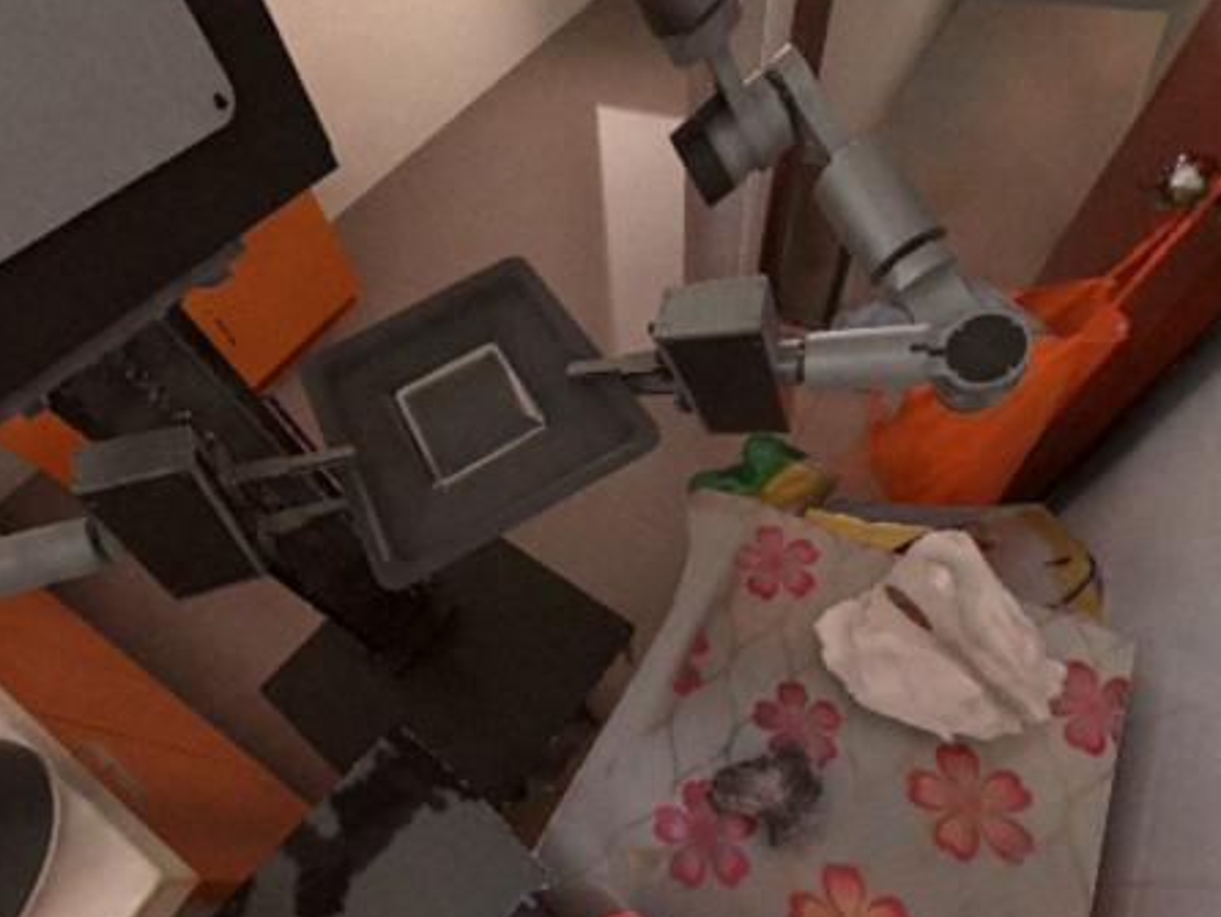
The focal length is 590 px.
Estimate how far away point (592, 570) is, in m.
1.472
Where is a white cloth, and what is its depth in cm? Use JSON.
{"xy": [885, 652], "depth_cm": 51.8}
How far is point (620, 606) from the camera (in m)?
1.415
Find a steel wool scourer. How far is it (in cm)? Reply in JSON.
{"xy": [778, 795], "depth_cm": 48.7}
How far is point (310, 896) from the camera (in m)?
0.470
